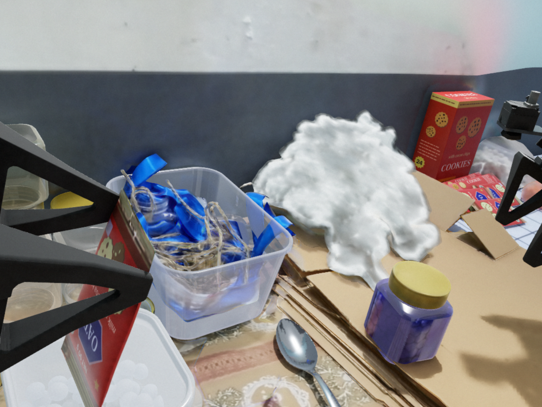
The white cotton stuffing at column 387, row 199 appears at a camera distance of 63.3 centimetres.
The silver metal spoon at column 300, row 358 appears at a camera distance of 47.7 centimetres.
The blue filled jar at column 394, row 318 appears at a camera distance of 44.8 centimetres.
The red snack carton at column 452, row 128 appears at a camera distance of 83.7 centimetres.
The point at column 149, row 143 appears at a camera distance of 56.8 centimetres.
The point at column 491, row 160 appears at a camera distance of 98.1 centimetres.
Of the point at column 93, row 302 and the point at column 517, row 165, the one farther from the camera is the point at column 517, row 165.
